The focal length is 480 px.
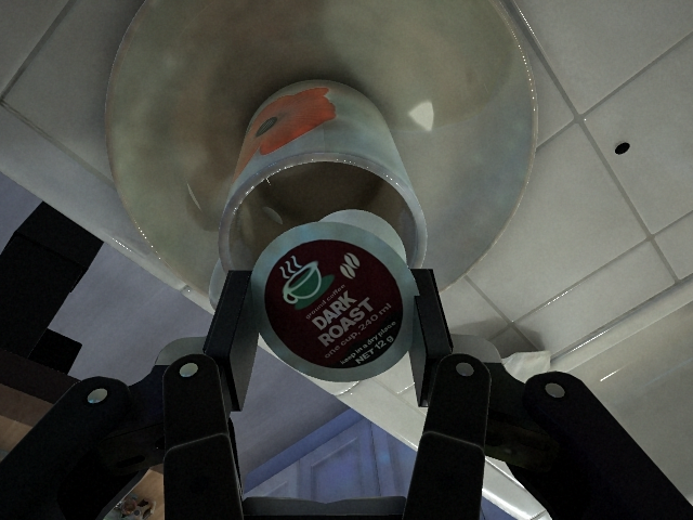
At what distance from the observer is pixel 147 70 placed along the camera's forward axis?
229 mm

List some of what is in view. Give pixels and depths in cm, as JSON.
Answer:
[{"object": "coffee pod", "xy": [355, 277], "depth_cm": 13.4}]

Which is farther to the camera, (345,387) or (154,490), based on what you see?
(154,490)

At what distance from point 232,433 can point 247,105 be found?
185mm

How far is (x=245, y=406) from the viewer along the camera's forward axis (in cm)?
177.4

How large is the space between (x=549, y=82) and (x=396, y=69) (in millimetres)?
88

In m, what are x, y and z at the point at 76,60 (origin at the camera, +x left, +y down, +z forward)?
(0.136, -0.100, 0.242)

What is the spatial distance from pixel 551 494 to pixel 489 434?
0.02 m

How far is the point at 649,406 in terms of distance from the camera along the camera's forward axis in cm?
67.4

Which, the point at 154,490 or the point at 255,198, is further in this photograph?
the point at 154,490

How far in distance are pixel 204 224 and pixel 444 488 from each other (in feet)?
0.78

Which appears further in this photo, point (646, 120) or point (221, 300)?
point (646, 120)

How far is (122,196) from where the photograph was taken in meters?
0.25

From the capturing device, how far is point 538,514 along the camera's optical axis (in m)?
0.54

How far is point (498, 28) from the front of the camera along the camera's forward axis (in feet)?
0.73

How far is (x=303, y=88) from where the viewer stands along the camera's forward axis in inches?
9.26

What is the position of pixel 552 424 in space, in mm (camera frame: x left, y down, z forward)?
(-42, 33, 98)

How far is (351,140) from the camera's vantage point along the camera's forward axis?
0.18 metres
